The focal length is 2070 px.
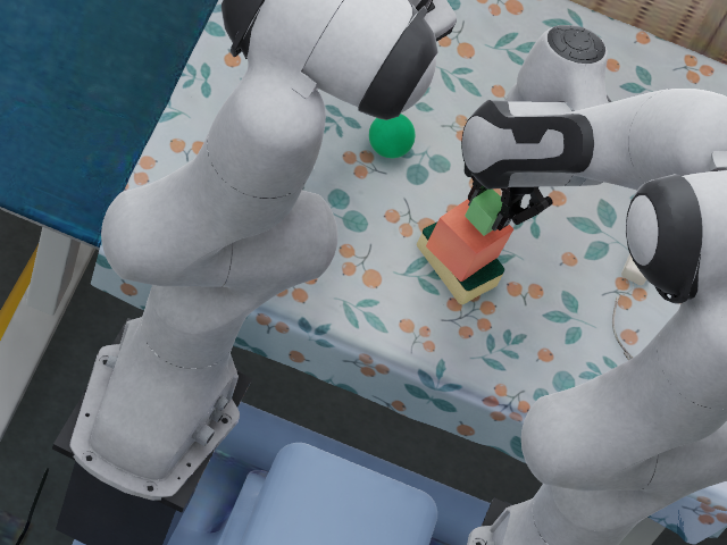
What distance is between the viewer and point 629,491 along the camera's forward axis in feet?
7.44

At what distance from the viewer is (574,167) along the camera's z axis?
215.4 cm

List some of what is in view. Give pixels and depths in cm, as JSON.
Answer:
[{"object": "small light green cube", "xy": [484, 214], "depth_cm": 258.8}, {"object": "green ball", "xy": [400, 139], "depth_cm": 274.5}]

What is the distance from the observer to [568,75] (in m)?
2.32

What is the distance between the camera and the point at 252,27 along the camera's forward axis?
1.97 meters

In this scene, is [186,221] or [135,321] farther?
[135,321]

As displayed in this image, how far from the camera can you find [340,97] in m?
1.99

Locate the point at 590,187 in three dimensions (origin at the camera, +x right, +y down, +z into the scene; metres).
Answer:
(0.313, -0.117, 2.850)

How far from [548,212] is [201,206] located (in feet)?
2.69

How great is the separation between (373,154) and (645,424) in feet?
2.64

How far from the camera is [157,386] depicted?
2.38 metres

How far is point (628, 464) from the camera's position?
7.028ft

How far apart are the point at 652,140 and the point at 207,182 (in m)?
0.45

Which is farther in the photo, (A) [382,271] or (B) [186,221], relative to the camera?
(A) [382,271]

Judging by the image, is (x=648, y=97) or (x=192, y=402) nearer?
(x=648, y=97)

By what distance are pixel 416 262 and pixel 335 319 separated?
0.15 m

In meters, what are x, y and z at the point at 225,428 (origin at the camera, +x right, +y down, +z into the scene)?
(-0.166, 0.188, 2.482)

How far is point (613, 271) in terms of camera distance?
2.78 meters
